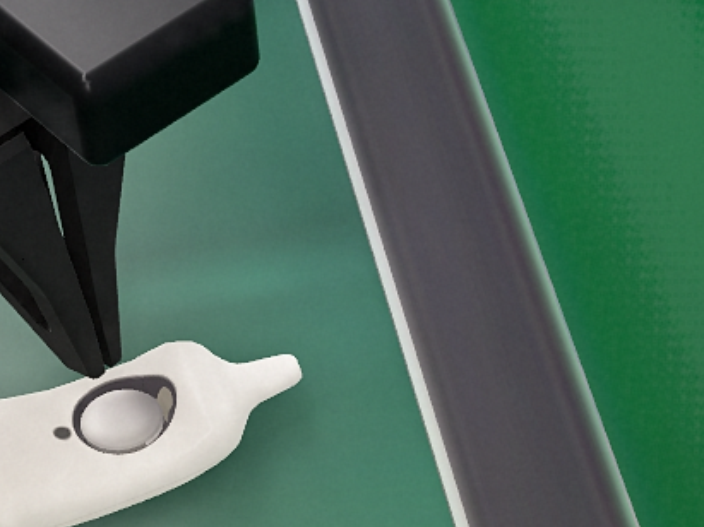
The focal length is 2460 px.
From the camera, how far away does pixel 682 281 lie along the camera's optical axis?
25.45 inches

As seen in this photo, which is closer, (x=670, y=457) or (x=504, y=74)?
(x=670, y=457)

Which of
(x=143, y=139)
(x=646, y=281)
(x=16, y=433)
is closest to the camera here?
(x=143, y=139)

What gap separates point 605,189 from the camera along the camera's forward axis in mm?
668

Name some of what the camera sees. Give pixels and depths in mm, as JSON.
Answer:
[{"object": "round grey disc", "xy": [120, 411], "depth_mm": 593}, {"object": "white handheld gadget", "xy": [50, 473], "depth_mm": 578}]

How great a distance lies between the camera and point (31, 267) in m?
0.541

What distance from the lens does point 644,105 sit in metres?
0.688

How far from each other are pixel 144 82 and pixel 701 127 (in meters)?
0.268

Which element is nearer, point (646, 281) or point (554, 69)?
point (646, 281)

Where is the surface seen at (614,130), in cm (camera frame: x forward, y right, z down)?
(68.2, 7.2, -3.7)

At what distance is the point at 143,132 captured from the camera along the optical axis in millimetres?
458

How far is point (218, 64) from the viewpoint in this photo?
462 mm

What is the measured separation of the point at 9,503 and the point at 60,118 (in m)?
0.147

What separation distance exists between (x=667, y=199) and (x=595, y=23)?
0.230 feet

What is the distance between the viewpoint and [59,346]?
57.5cm

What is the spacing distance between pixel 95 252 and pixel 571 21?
21.0cm

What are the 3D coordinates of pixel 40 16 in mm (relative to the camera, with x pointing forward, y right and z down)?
(454, -57, -46)

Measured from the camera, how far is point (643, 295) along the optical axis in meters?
0.644
